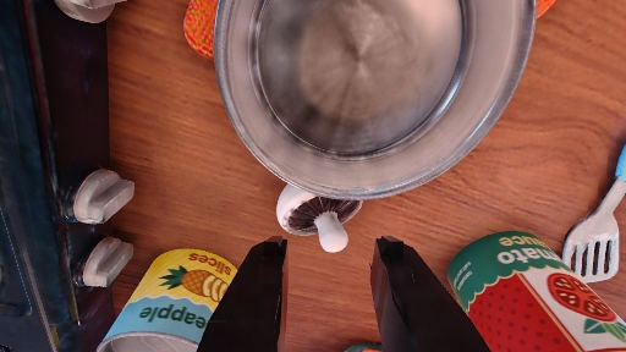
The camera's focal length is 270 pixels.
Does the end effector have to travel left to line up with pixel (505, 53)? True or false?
False
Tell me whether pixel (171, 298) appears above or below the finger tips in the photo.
In the photo, pixel (171, 298) is below the finger tips.
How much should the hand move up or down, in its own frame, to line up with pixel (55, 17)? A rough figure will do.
It's 8 centimeters up in the gripper's frame.
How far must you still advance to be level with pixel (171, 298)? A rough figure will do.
3 centimeters from the fingertips.
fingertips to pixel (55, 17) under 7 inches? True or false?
True
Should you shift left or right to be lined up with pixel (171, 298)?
Pixel (171, 298)? left.
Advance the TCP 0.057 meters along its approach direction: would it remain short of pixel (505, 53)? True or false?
False
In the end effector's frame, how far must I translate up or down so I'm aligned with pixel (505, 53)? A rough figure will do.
You'd move 7 centimeters up.
